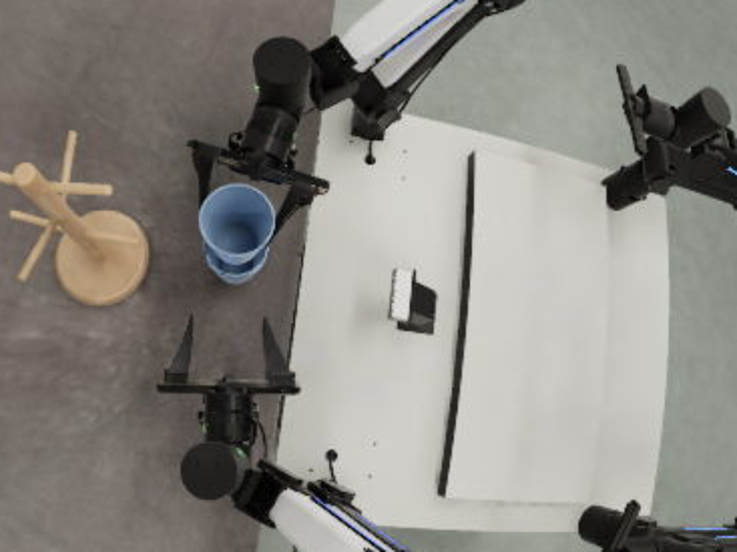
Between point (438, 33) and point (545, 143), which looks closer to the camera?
point (438, 33)

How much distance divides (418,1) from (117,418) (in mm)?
679

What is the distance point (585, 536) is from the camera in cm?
82.0

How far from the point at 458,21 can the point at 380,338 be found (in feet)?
1.528

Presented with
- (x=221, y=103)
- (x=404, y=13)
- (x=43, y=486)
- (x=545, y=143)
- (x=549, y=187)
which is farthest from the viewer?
(x=545, y=143)

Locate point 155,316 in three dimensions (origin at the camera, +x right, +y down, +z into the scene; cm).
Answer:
(-30.7, 5.6, 74.4)

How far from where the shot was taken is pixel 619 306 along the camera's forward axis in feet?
3.097

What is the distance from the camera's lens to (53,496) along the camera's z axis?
651 mm

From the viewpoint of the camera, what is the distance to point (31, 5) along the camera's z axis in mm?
793

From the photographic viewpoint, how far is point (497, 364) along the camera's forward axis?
825mm

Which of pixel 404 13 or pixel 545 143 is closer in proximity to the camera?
pixel 404 13

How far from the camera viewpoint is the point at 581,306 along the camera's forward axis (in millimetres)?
884

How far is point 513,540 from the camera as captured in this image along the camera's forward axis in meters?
1.580

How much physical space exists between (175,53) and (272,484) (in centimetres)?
70.8

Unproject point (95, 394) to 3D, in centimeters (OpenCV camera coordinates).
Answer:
(-39.0, 16.9, 69.9)

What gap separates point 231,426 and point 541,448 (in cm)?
50.5

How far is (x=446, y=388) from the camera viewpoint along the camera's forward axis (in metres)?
0.833
